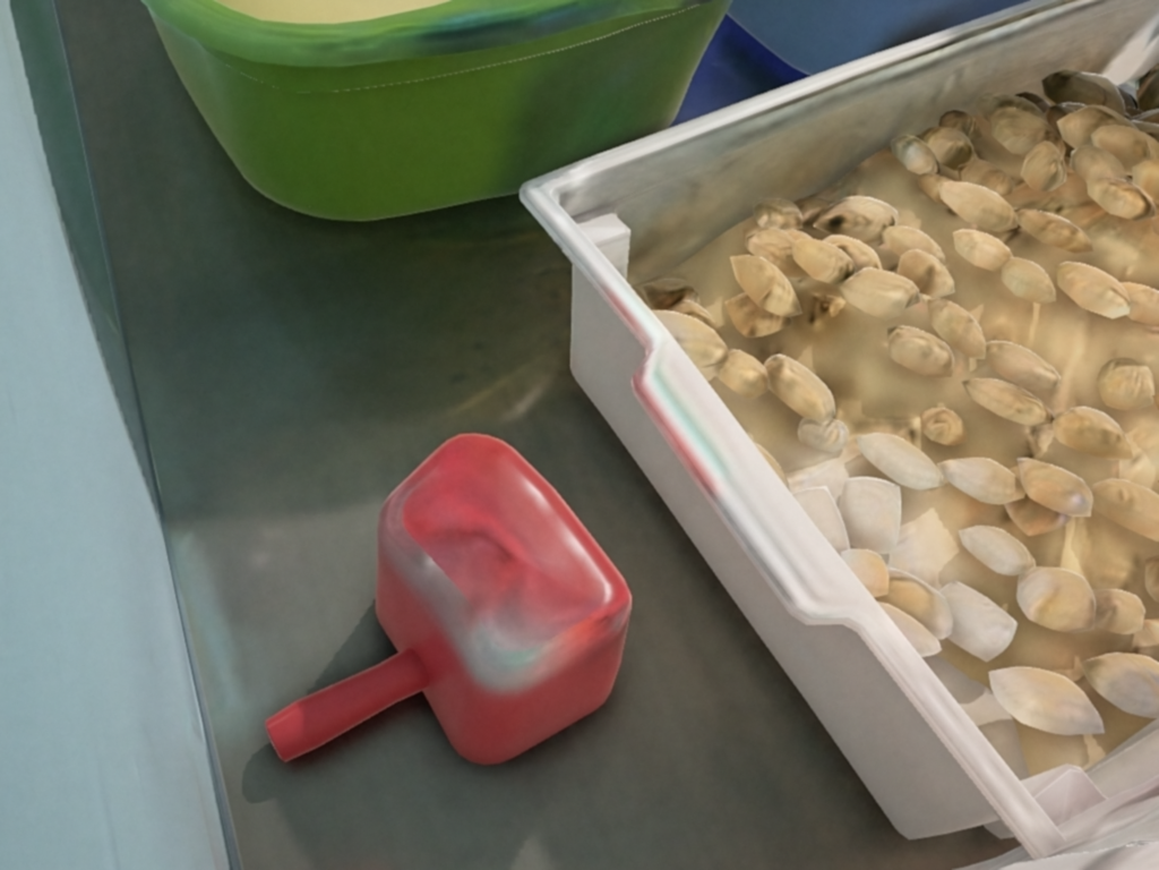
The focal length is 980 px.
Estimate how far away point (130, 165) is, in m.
0.50
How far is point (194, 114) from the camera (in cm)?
52.3
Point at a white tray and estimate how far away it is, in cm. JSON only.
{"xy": [924, 738], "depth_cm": 31.0}
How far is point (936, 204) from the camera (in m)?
0.48
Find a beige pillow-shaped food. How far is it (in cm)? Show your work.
Pixel: (772, 298)
Opposite edges: (740, 256), (792, 316)
Apparent size = sqrt((792 - 740)^2 + (316 - 256)^2) = 79 px
Real size: about 3.5 cm
Distance from the camera = focal length * real size / apparent size = 980 * 3.5 / 79 = 43.4 cm
